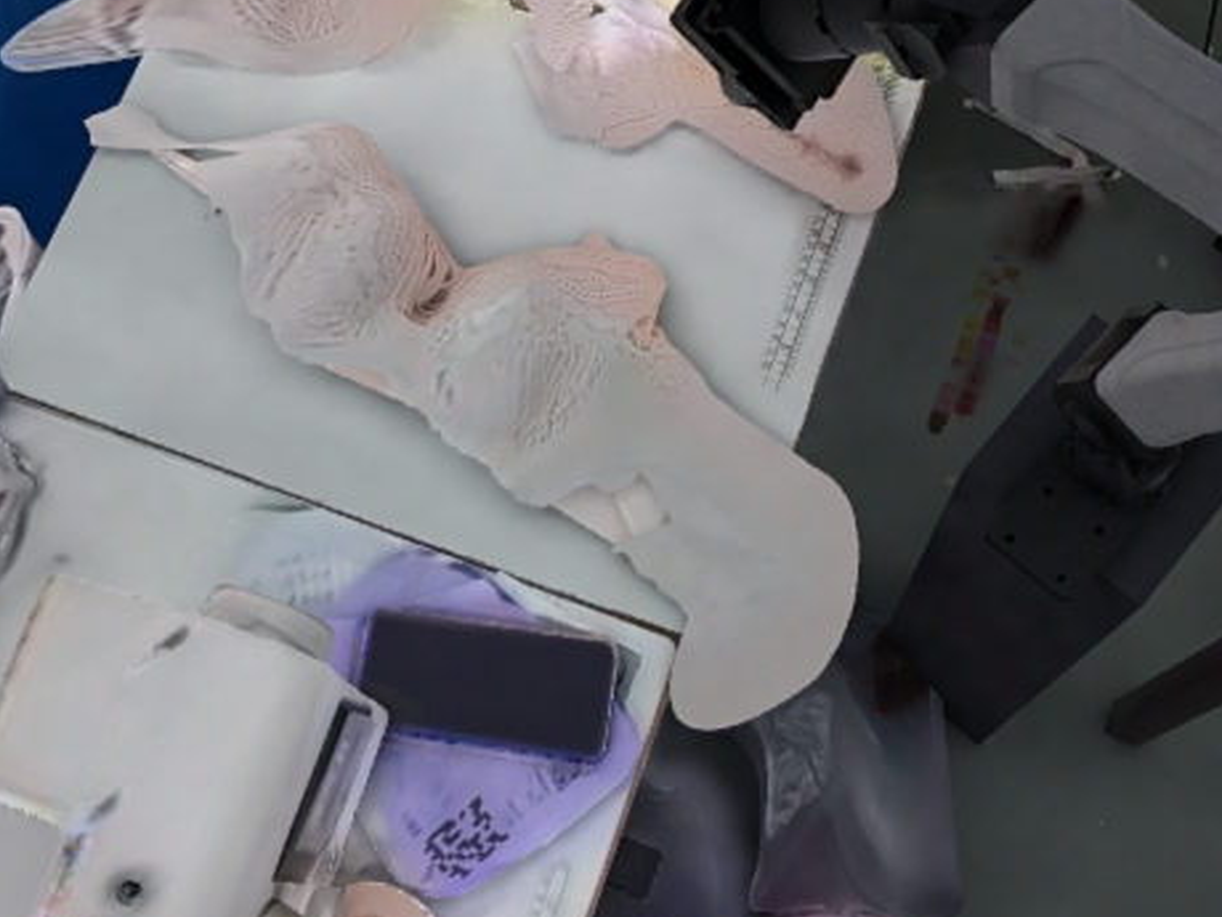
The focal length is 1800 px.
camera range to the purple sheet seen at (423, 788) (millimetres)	1129
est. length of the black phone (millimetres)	162
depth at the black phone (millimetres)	1140
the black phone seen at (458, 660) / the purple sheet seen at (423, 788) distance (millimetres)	82
